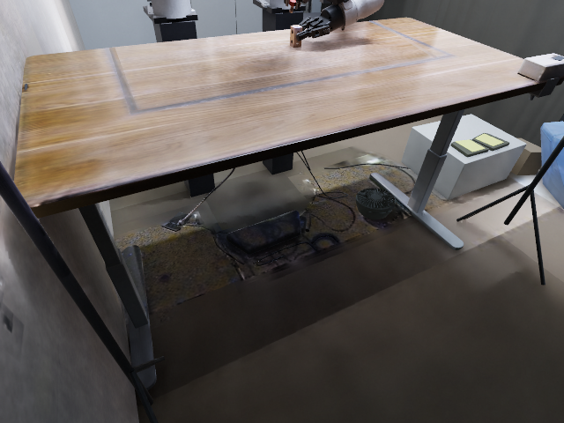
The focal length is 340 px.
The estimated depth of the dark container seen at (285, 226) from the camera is 168.8 centimetres.
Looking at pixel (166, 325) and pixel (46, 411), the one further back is pixel (166, 325).
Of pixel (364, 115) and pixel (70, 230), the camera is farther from pixel (70, 230).
